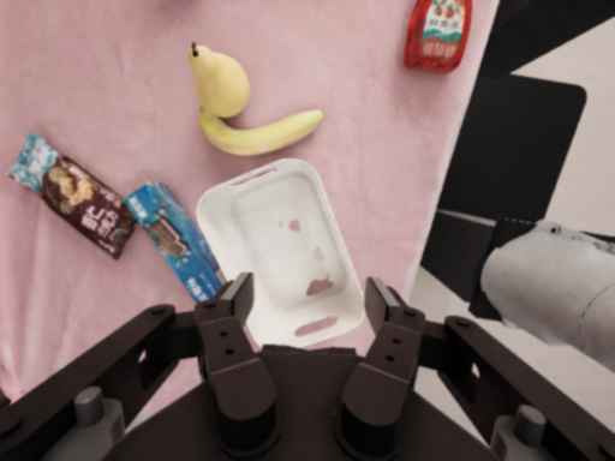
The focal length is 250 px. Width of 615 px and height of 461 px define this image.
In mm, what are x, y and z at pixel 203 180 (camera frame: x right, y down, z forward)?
(-171, -82, 409)

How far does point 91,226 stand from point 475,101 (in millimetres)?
1145

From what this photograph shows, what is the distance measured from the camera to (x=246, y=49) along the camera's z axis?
36.8cm

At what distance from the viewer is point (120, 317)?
465mm

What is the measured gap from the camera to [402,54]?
0.349 metres

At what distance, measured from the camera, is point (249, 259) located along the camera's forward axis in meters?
0.405

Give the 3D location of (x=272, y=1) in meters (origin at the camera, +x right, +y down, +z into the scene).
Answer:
(-0.051, -0.327, 0.355)

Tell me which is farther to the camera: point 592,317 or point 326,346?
point 326,346

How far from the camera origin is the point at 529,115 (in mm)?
879

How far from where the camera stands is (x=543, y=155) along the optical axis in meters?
0.904

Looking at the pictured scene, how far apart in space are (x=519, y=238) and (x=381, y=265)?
0.213m

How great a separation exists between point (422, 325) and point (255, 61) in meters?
0.418

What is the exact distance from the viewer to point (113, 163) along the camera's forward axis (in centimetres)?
40.7

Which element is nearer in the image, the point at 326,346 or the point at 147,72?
the point at 147,72

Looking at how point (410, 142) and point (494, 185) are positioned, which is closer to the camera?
point (410, 142)

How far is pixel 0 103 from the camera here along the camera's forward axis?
39.4 cm

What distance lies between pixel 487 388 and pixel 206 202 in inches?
12.35
